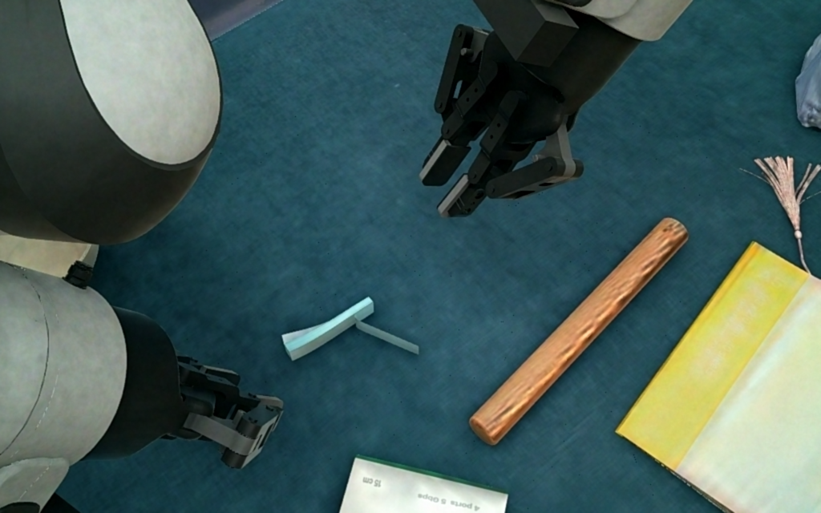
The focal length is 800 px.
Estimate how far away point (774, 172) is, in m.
0.706
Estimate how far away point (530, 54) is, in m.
0.392
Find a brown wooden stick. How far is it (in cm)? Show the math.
Pixel: (573, 345)
Edges: (567, 318), (591, 341)
Span in pixels = √((591 − 567)² + (341 − 318)²) = 33 px
True span ≈ 2.5 cm
Depth = focal length × true span ÷ span in pixels = 800 × 2.5 ÷ 33 = 60.6 cm
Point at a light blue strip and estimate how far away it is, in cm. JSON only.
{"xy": [297, 345], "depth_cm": 60.3}
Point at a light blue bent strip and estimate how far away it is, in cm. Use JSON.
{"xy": [373, 329], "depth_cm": 61.7}
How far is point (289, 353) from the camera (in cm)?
61.2
